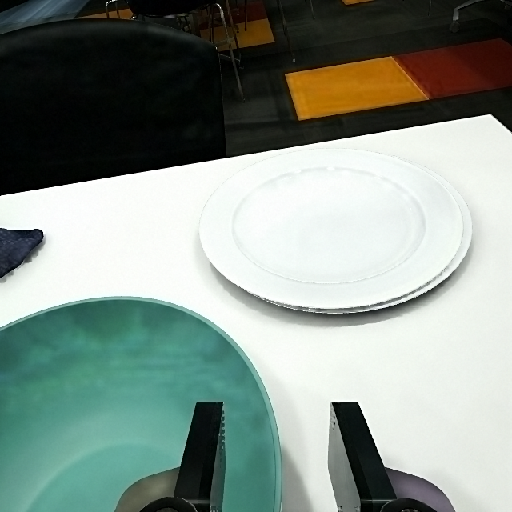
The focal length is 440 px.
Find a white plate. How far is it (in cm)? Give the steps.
Location: (339, 251)
Opposite edges: (198, 228), (463, 228)
Span in pixels = 463 - 198 = 265 px
True span: about 18.4 cm
Distance = focal length * true span / span in pixels = 440 * 18.4 / 265 = 30.6 cm
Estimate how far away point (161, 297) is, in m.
0.306
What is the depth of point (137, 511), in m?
0.088
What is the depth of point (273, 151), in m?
0.434
